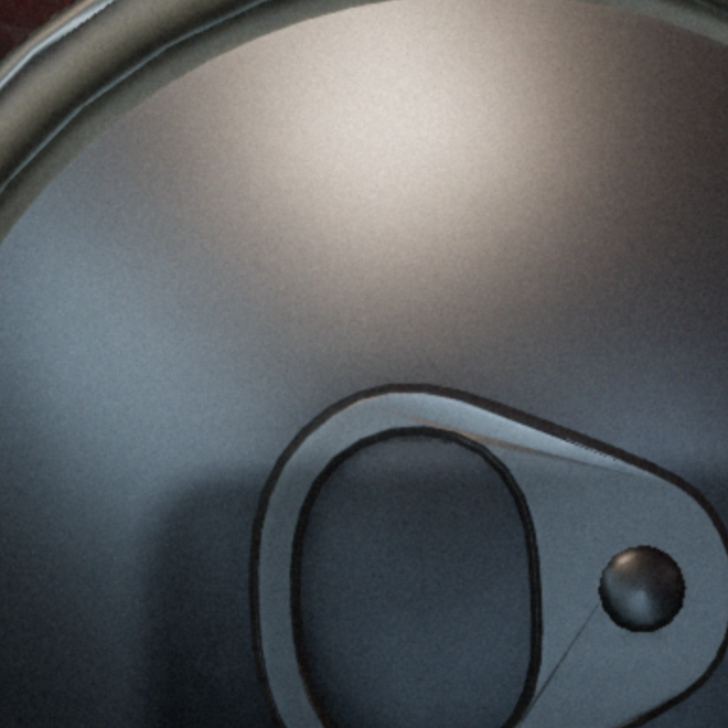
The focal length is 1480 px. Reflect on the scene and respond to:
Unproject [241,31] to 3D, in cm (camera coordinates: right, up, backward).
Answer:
(-0.7, 1.9, -8.5)

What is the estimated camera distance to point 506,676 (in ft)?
0.269

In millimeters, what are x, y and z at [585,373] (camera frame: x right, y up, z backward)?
(12, -1, -82)

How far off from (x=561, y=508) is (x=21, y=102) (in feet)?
0.125

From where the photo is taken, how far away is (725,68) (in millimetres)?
85

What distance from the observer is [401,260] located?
0.083 metres

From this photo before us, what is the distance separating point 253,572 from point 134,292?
17 millimetres

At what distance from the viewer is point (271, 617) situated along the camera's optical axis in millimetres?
81

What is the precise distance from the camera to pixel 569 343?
0.083 metres

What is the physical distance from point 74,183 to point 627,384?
0.110ft

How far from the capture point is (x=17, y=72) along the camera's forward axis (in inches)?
3.22

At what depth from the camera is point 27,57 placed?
0.082 m

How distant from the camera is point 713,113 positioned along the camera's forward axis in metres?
0.085

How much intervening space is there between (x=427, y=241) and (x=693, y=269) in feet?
0.049

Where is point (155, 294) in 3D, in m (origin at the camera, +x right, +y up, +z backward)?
(-0.012, 0.004, -0.084)

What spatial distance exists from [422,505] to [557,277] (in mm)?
15

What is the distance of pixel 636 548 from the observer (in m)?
0.081
